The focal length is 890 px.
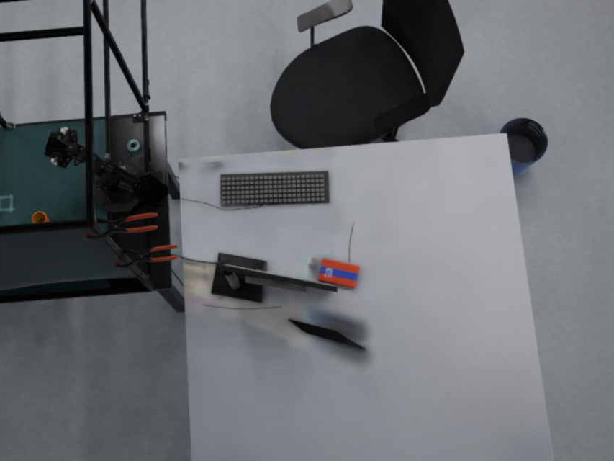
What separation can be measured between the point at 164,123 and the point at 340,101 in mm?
807

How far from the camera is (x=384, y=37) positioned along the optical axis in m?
4.064

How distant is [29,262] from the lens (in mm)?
2993

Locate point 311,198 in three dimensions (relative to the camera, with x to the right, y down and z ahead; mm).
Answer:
(17, -129, 3597)

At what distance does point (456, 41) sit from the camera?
11.187 feet

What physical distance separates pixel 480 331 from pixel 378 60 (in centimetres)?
133.7

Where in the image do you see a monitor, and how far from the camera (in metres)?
(252, 279), 3.232 metres

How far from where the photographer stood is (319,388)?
3422 mm

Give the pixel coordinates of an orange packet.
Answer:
(345,275)

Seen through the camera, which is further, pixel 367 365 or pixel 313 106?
pixel 313 106

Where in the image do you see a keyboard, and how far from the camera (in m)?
[266,192], 3.605 m

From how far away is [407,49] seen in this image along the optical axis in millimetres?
4041

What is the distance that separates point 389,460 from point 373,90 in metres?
1.623

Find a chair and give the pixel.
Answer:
(384, 94)

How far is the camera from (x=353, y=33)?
160.24 inches

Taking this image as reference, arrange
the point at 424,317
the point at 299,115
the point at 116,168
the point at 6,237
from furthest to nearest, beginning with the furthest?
the point at 299,115 > the point at 424,317 > the point at 116,168 > the point at 6,237

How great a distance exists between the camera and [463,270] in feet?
11.585

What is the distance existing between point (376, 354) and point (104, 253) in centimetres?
114.1

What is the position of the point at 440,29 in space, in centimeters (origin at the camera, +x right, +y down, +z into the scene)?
(52.4, -78.8, 350.5)

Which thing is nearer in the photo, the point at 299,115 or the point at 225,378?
the point at 225,378

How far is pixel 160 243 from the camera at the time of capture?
3.561 metres
